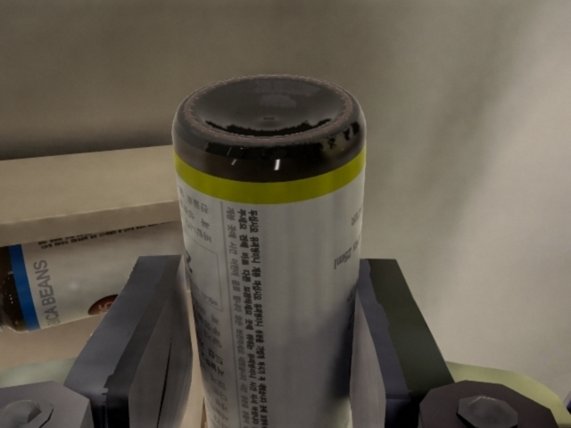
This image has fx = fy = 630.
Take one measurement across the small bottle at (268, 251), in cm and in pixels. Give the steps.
True size ≈ 2.3 cm
Opposite edges: (185, 251), (360, 251)
Apparent size = 360 - 185 = 175 px
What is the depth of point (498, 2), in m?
0.177
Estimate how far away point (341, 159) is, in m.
0.070
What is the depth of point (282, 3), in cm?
15.0
